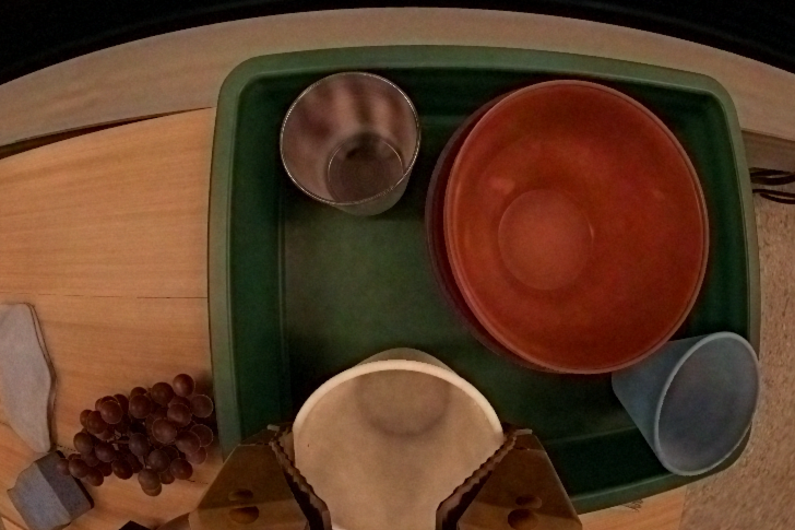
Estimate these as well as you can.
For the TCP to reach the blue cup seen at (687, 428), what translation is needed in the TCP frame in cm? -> 18.3 to the right; 4.2 down; 3.4 forward
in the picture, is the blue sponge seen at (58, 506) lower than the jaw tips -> Yes.
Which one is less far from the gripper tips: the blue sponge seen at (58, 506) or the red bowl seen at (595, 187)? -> red bowl
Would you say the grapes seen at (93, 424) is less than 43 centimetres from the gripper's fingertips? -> Yes.
